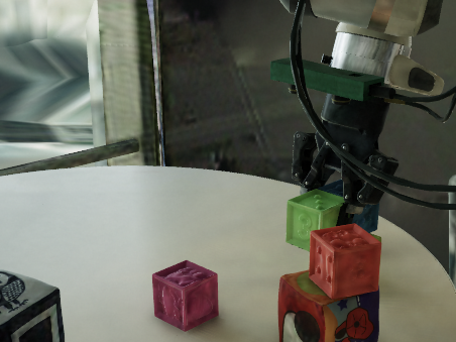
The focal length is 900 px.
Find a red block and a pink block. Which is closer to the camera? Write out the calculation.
Red block: pixel (357, 254), depth ≈ 90.3 cm
Pink block: pixel (190, 287), depth ≈ 100.0 cm
Compare the depths: 90.3 < 100.0
Closer: red block
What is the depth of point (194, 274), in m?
1.033
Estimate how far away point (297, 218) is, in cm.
105.9
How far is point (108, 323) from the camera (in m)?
1.037
